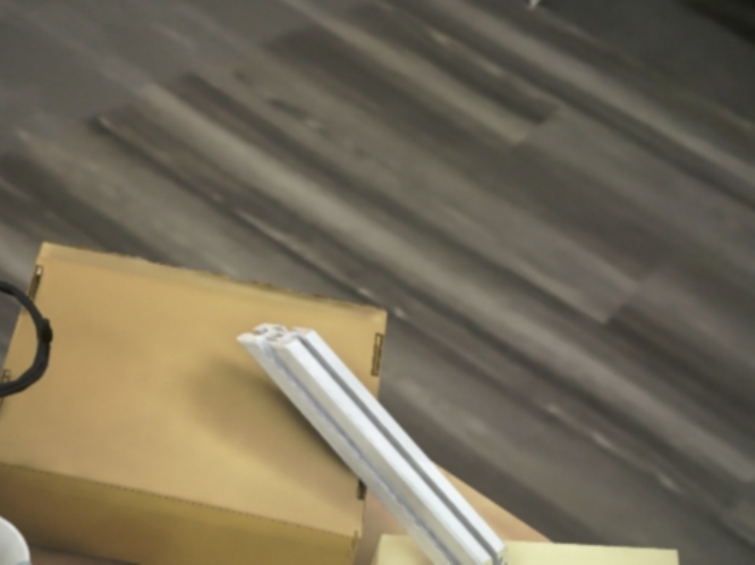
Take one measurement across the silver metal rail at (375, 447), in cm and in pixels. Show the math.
True size ≈ 5.2 cm
Endpoints: (352, 469), (400, 426)
Apparent size = √((400 - 352)² + (469 - 426)²) = 64 px
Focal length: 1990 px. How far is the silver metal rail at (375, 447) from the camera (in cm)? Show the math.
Distance from the camera = focal length × true size / apparent size = 1990 × 5.2 / 64 = 161.7 cm
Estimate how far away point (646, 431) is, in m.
3.035
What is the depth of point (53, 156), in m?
3.219
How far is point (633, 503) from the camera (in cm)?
292.4
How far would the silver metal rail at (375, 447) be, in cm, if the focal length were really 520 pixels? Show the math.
Distance from the camera = focal length × true size / apparent size = 520 × 5.2 / 64 = 42.2 cm
